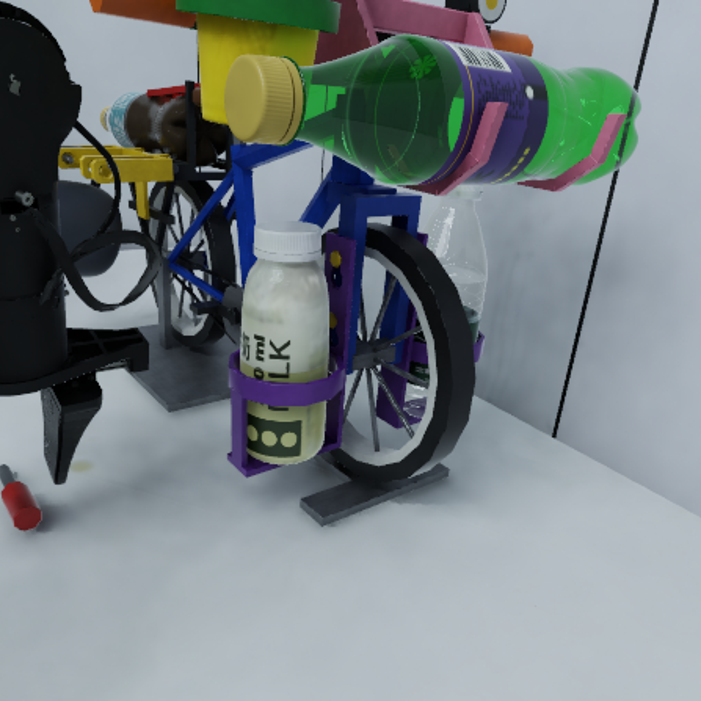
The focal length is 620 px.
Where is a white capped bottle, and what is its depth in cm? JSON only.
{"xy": [273, 344], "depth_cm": 36.2}
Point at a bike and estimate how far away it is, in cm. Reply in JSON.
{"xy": [406, 270], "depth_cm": 37.3}
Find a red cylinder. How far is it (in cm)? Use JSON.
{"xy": [18, 508], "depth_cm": 37.9}
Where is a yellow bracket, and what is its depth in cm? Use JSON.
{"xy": [140, 171], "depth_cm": 52.0}
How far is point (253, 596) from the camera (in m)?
0.351
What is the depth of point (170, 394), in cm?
56.2
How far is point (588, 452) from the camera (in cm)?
52.5
